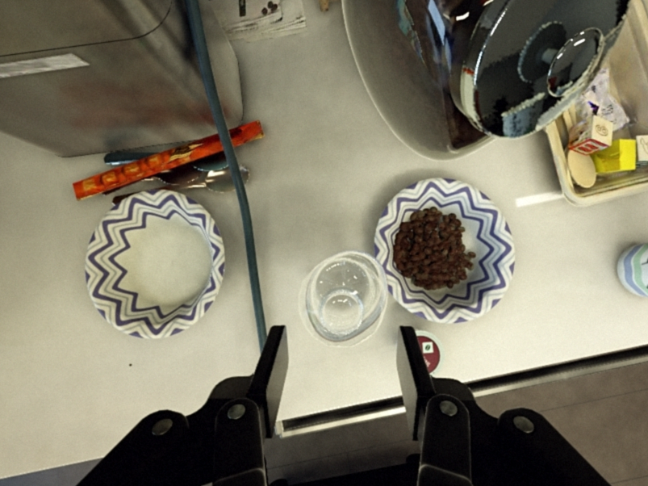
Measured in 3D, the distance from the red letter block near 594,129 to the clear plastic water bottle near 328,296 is 34.5 cm.
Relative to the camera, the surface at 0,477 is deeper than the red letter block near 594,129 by 6.9 cm.
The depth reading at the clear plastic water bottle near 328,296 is 18.0 cm.
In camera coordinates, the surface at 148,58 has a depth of 24.2 cm.
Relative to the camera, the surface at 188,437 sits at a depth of 9.1 cm.
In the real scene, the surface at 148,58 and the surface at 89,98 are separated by 8.2 cm, point to point.
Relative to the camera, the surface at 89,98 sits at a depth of 28.4 cm.
